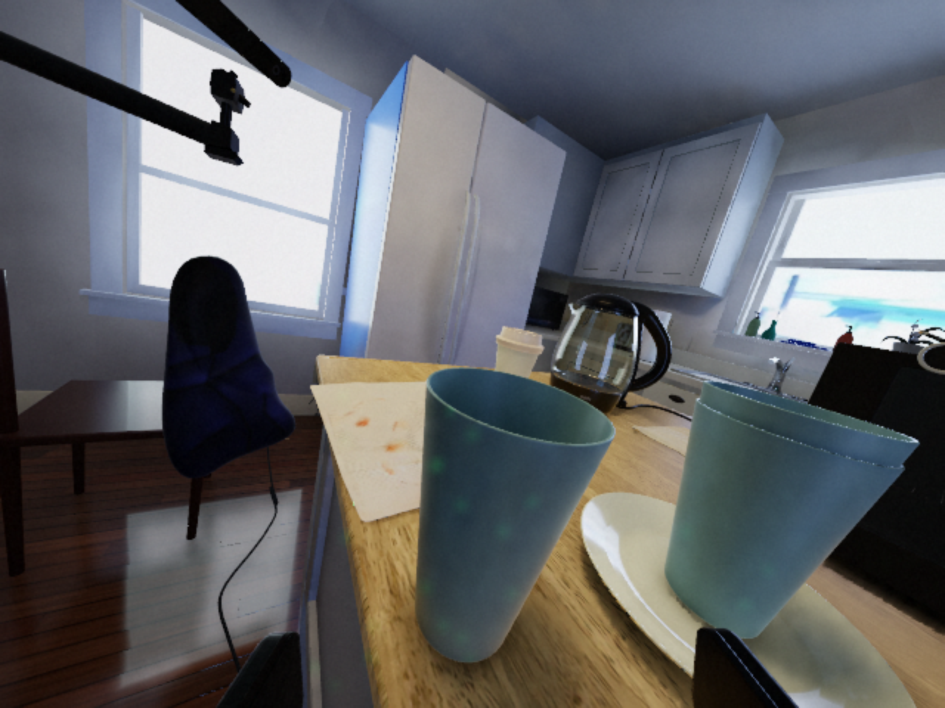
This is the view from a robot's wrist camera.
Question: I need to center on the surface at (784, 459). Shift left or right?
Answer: right

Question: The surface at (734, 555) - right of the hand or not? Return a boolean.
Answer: true

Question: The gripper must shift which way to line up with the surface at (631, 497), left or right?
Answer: right

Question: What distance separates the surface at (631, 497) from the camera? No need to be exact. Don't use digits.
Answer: twenty-eight centimetres

